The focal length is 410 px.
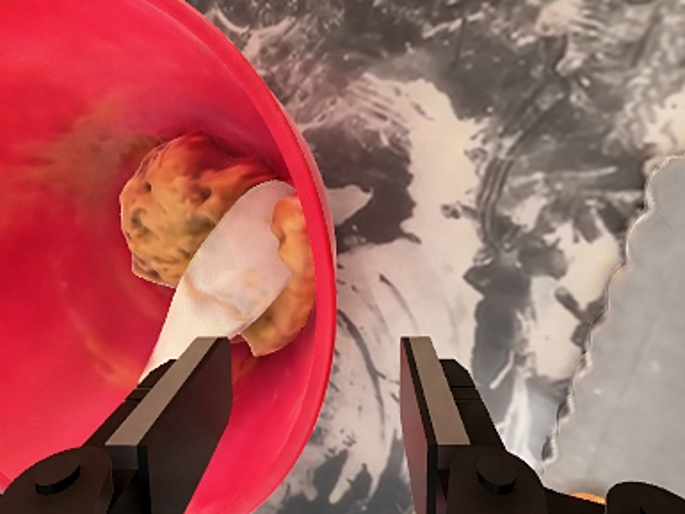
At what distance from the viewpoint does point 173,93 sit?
0.750 feet

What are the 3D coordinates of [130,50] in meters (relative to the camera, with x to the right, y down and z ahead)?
(-0.111, -0.114, 0.201)

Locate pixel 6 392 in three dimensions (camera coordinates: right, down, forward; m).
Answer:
(-0.184, 0.065, 0.254)

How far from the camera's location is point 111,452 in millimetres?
71

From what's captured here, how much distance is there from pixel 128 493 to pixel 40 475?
0.013m

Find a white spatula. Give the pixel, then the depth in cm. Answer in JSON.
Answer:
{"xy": [232, 280], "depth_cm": 20.7}

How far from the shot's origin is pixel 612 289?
19.2 cm

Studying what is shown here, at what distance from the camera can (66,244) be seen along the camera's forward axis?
0.279 m

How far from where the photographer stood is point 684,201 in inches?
6.69

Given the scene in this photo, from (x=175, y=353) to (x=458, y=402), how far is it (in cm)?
15.9

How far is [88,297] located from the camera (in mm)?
287

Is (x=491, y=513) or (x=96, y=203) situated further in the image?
(x=96, y=203)

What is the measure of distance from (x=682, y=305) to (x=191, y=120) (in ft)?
0.895

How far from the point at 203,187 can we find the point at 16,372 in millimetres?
154

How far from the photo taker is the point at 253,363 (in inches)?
10.14

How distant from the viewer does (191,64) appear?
0.202 meters
